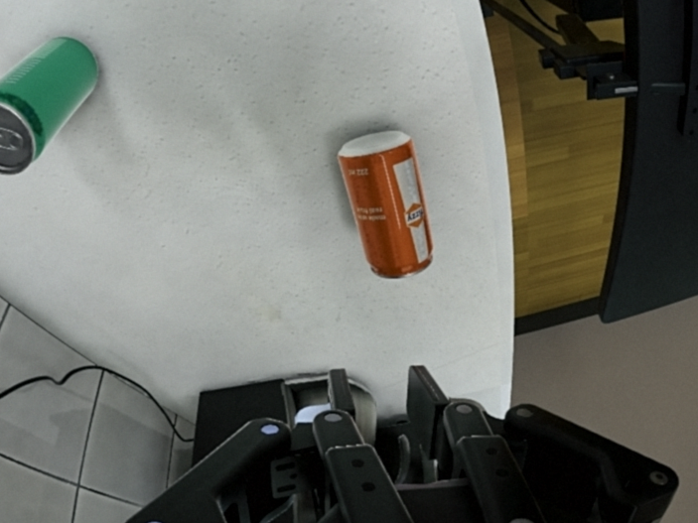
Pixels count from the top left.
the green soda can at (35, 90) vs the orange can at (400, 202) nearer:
green soda can
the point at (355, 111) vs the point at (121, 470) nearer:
point at (355, 111)
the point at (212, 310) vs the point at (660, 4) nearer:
point at (660, 4)
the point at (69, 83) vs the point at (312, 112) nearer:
point at (69, 83)
